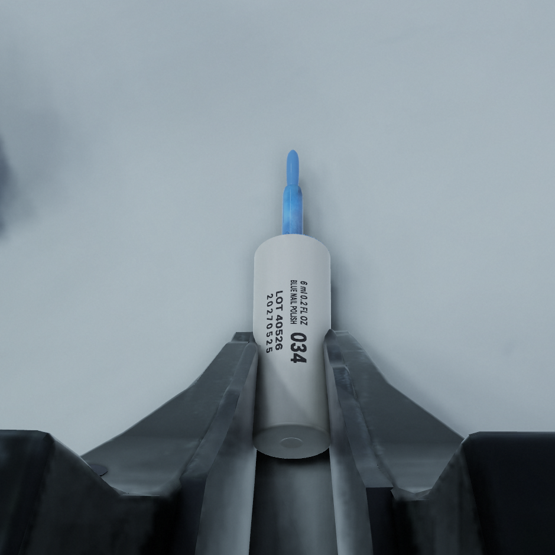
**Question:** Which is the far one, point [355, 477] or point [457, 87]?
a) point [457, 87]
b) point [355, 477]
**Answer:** a

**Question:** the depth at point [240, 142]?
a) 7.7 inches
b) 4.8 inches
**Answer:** a

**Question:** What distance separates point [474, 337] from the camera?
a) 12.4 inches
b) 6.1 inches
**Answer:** b

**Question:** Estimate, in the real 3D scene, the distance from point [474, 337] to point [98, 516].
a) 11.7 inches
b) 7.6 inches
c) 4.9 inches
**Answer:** c

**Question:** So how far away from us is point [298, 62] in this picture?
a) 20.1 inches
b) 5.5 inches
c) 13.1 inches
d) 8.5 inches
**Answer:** d

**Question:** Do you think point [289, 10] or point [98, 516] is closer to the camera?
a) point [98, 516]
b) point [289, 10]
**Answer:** a

